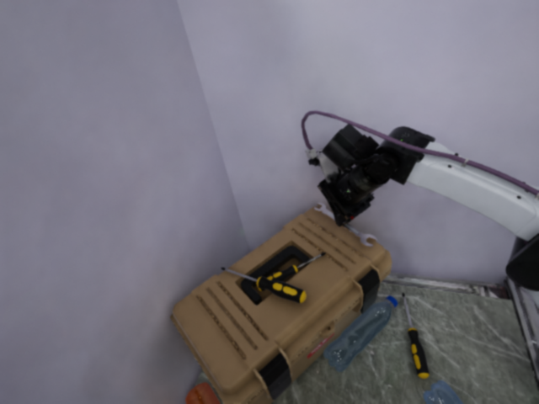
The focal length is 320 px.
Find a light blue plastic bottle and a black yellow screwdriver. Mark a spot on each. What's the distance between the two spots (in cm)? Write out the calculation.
Light blue plastic bottle: pixel (337, 351), depth ≈ 70.5 cm
Black yellow screwdriver: pixel (280, 273), depth ≈ 68.3 cm
Gap in the image plane ≈ 21.4 cm
Depth gap = 70.5 - 68.3 = 2.2 cm
Distance = √(gap in the image plane² + depth gap²) = √(21.4² + 2.2²) = 21.5 cm
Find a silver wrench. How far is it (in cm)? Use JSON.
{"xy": [347, 225], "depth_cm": 72.9}
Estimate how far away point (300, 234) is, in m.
0.767
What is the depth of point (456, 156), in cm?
46.6
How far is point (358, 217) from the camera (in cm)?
85.8
